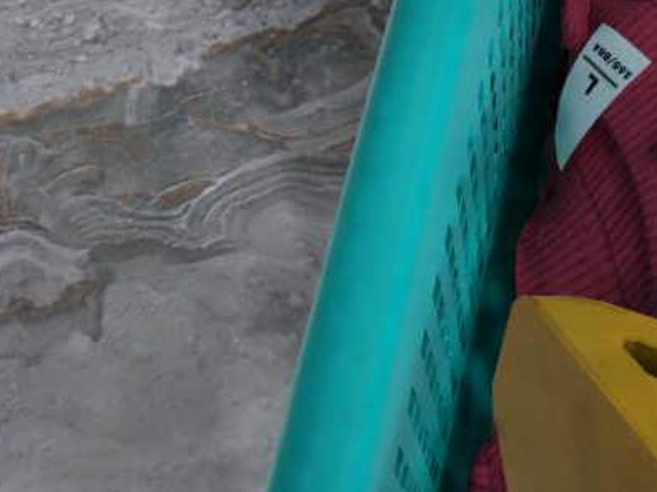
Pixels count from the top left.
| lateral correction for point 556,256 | Right by 7.6 cm. |
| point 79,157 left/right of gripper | Left. |
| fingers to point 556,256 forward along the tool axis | 9.6 cm. |
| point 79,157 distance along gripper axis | 16.2 cm. |
